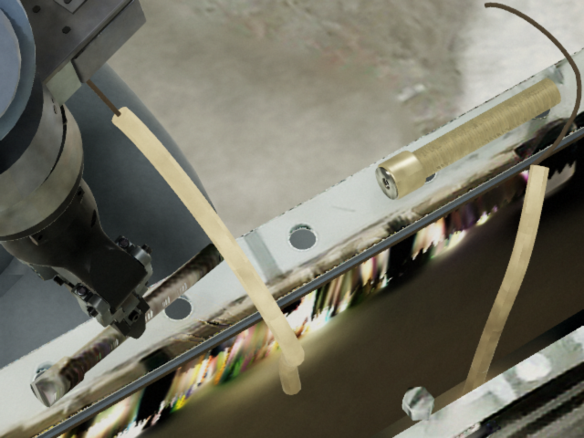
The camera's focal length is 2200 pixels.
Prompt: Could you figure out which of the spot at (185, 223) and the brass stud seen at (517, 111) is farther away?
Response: The spot at (185, 223) is farther.

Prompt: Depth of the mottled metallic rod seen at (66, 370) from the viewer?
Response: About 113.7 cm from the camera.

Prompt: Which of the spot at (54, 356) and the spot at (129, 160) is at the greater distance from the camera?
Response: The spot at (129, 160) lies farther out.

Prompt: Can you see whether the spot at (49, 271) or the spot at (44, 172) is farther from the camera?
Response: The spot at (49, 271), by depth.

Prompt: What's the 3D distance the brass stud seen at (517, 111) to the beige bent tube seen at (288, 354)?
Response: About 19.9 cm.

